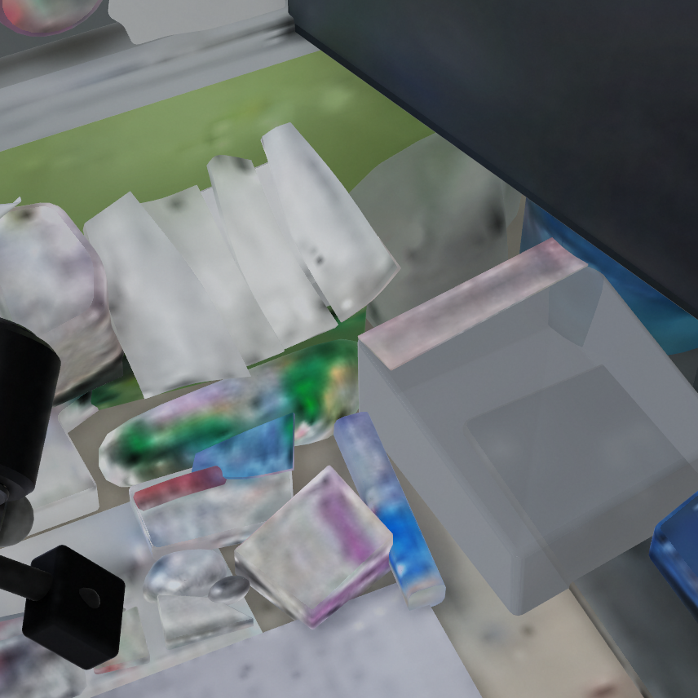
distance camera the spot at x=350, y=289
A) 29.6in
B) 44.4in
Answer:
B
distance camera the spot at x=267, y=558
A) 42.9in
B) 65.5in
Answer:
A
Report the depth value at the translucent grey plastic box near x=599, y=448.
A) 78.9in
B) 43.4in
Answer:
B
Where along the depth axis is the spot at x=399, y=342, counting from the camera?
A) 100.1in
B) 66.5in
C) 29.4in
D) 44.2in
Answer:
D
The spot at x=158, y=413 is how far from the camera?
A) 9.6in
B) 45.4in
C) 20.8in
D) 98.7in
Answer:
B
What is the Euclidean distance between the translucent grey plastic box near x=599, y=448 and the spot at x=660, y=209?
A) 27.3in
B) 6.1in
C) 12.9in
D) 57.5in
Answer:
B
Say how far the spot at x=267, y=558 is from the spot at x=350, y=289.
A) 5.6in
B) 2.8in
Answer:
A
